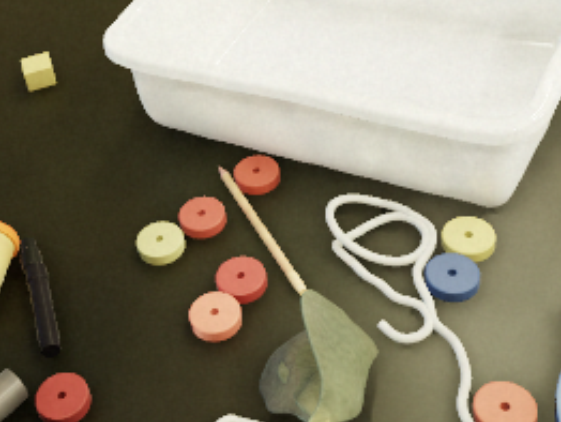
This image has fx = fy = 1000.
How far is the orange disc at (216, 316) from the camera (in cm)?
69.2
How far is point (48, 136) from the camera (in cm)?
91.8
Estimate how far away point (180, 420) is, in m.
0.65
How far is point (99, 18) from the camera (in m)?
1.06
